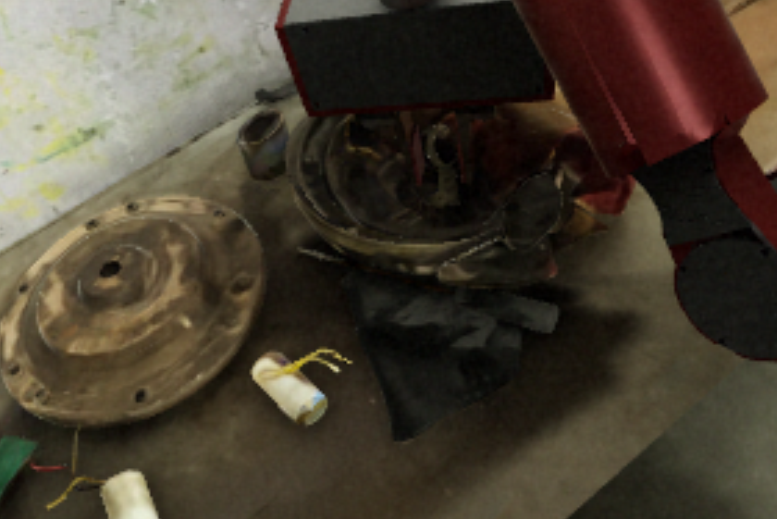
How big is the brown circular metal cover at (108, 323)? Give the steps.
Actual size ≈ 21.6 cm
Endpoints: (2, 377), (263, 247)
Size in the image = √((263 - 2)² + (377 - 247)²) = 292 px
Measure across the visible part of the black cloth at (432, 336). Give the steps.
Actual size ≈ 9.0 cm
Endpoints: (369, 358), (492, 316)
Size in the image = √((492 - 369)² + (358 - 316)²) = 130 px
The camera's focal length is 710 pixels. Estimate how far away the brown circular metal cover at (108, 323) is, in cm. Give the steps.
Distance = focal length × actual size / size in the image = 710 × 21.6 / 292 = 52.5 cm
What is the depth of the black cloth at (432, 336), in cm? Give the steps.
Distance = focal length × actual size / size in the image = 710 × 9.0 / 130 = 49.2 cm
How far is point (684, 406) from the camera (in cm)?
44.6
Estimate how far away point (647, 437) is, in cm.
44.0
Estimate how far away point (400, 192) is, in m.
0.586
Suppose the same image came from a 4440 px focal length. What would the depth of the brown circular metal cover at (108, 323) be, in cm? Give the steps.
Distance = focal length × actual size / size in the image = 4440 × 21.6 / 292 = 328.4 cm
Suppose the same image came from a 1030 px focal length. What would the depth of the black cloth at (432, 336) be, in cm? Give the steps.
Distance = focal length × actual size / size in the image = 1030 × 9.0 / 130 = 71.3 cm
